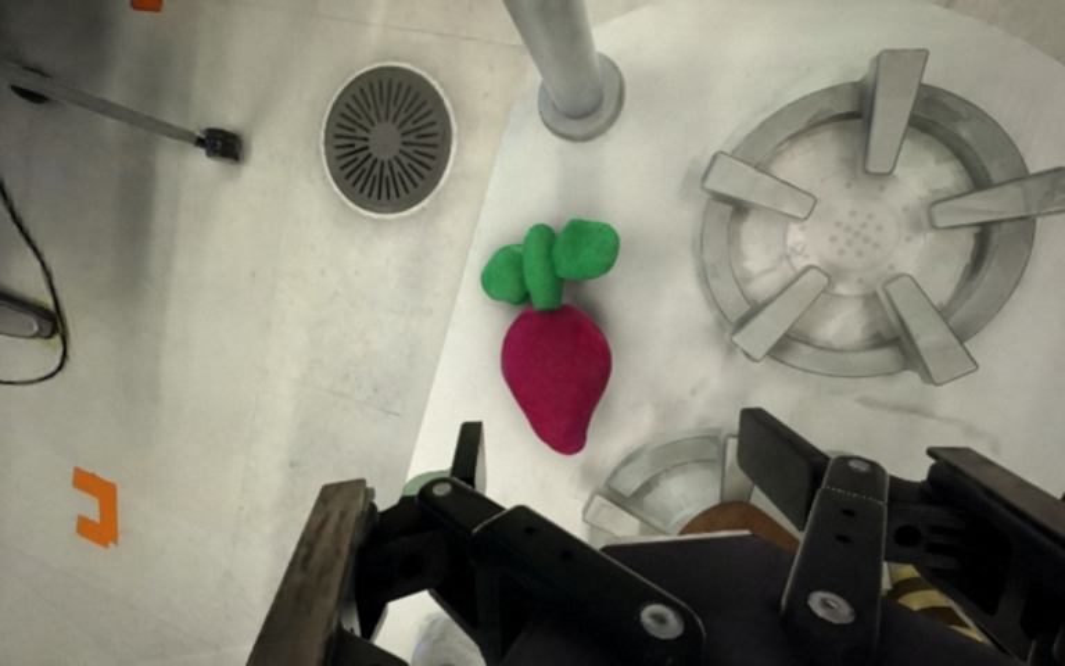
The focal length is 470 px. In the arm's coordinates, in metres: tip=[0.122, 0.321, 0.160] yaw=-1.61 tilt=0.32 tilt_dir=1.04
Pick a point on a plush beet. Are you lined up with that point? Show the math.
Plush beet: at (565, 378)
Where the gripper would land: (617, 377)
Error right in the picture ~ -0.020 m
Error up in the picture ~ 0.009 m
Picture right, in the arm's axes = (cos(yaw), sin(yaw)) = (cos(-1.61), sin(-1.61)) = (-0.039, -0.999)
Picture up, in the arm's axes = (-sin(yaw), cos(yaw)) = (0.999, -0.039)
Move = error right * picture right + error up * picture up = -0.020 * (-0.039, -0.999) + 0.009 * (0.999, -0.039) = (0.010, 0.020) m
Target = tip + move = (0.122, 0.321) + (0.010, 0.020) = (0.132, 0.341) m
Length of the move = sqrt(0.010**2 + 0.020**2) = 0.022 m
Lined up (within 0.02 m)? 0.022 >= 0.02, so no
